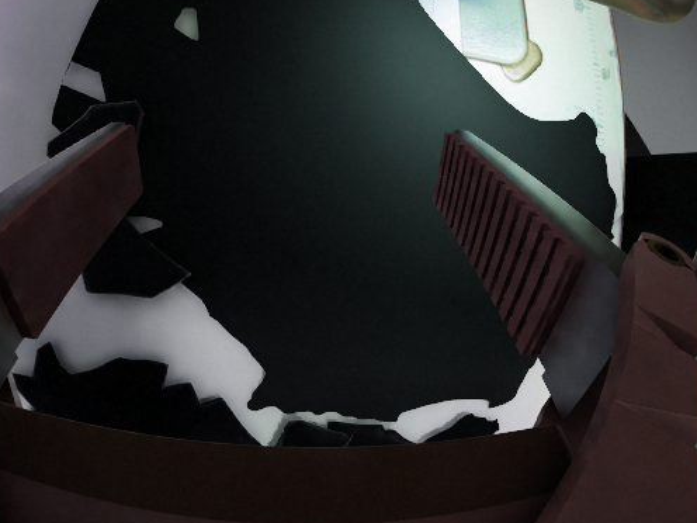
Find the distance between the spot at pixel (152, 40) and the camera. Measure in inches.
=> about 8 inches
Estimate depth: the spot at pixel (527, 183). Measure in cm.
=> about 7 centimeters
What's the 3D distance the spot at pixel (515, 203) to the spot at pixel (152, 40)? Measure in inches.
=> about 9 inches
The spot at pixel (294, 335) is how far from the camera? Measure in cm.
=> about 23 centimeters
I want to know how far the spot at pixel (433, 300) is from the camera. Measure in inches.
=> about 9 inches
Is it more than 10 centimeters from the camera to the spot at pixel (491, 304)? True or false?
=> true
